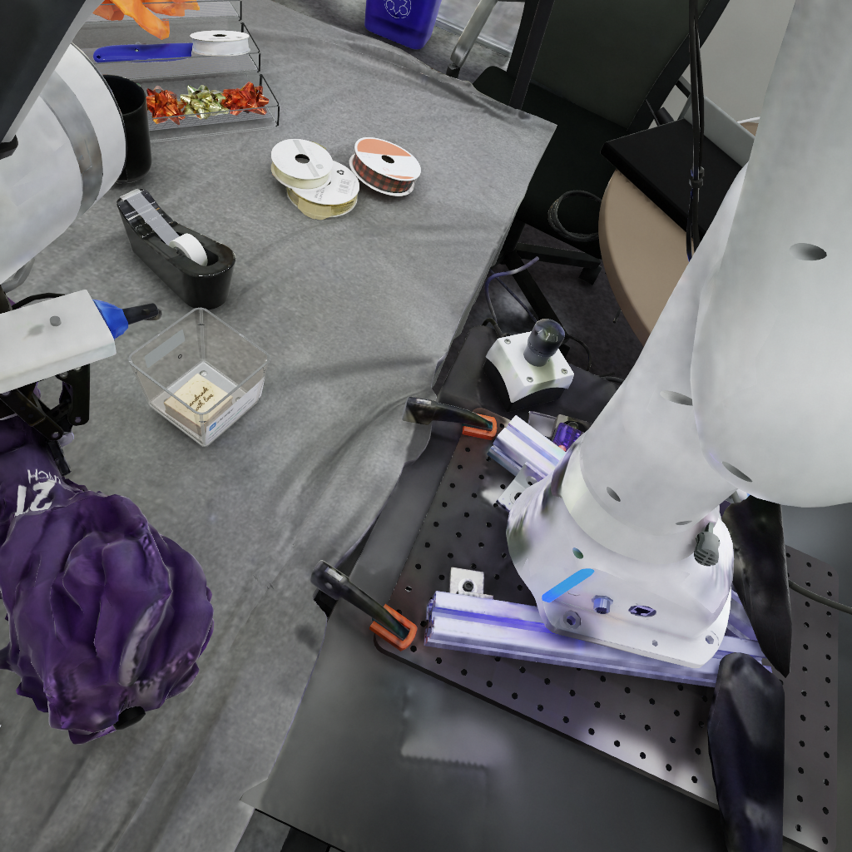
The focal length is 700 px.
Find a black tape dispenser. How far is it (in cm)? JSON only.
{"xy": [139, 228], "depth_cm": 80.0}
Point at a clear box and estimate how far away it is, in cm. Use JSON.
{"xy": [188, 337], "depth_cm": 72.9}
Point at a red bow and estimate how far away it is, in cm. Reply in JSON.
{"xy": [237, 99], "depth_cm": 99.6}
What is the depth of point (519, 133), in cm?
116.6
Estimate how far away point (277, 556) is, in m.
0.672
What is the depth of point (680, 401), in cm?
46.8
